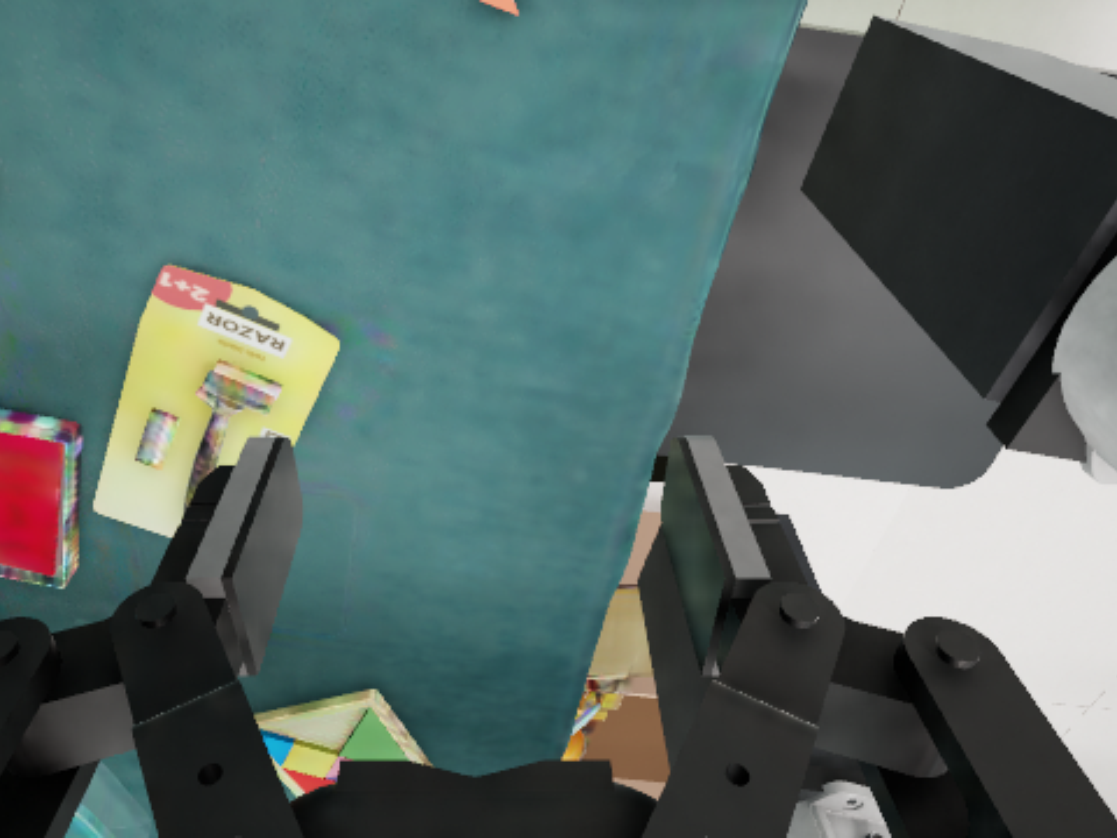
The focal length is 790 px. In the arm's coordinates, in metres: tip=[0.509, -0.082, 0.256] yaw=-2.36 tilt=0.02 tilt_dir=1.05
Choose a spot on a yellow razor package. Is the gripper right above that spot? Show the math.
Yellow razor package: at (259, 366)
Where the gripper would land: (499, 127)
Offset right in the image ≈ -0.125 m
Offset up in the image ≈ -0.123 m
Image right, in the arm's axes = (cos(yaw), sin(yaw)) = (cos(-2.36), sin(-2.36)) = (-0.710, -0.704)
Image up, in the arm's axes = (-sin(yaw), cos(yaw)) = (0.704, -0.710)
Move = offset right · image right + offset up · image up = -0.125 · (-0.710, -0.704) + (-0.123) · (0.704, -0.710) = (0.002, 0.175) m
Target = tip + move = (0.509, -0.082) + (0.002, 0.175) = (0.511, 0.093) m
Distance to move = √(0.002² + 0.175²) = 0.175 m
Lined up (within 0.02 m)? 0.175 ≥ 0.02, so no
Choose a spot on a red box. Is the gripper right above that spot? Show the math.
Red box: at (17, 471)
Where the gripper would land: (499, 127)
Offset right in the image ≈ -0.268 m
Offset up in the image ≈ -0.185 m
Image right, in the arm's axes = (cos(yaw), sin(yaw)) = (cos(-2.36), sin(-2.36)) = (-0.710, -0.704)
Image up, in the arm's axes = (-sin(yaw), cos(yaw)) = (0.704, -0.710)
Move = offset right · image right + offset up · image up = -0.268 · (-0.710, -0.704) + (-0.185) · (0.704, -0.710) = (0.060, 0.320) m
Target = tip + move = (0.509, -0.082) + (0.060, 0.320) = (0.569, 0.238) m
Distance to move = √(0.060² + 0.320²) = 0.326 m
Lined up (within 0.02 m)? 0.326 ≥ 0.02, so no
